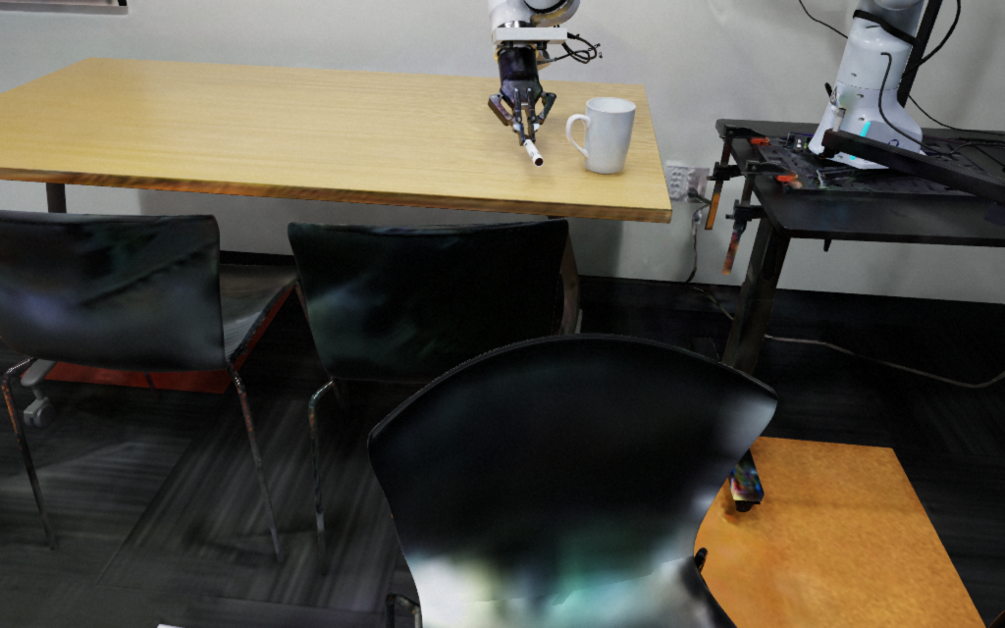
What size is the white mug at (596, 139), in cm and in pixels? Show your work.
Physical span ≈ 14.3 cm
Edges: (591, 172), (604, 97)
Span in pixels = √((604 − 591)² + (172 − 97)²) = 76 px
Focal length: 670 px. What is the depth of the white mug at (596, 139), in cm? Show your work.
Distance = focal length × physical span / span in pixels = 670 × 14.3 / 76 = 126.1 cm
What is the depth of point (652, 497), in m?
0.913
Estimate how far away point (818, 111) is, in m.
1.933
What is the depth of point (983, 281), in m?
2.174
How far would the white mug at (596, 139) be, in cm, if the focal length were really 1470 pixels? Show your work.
Distance = focal length × physical span / span in pixels = 1470 × 14.3 / 76 = 276.6 cm
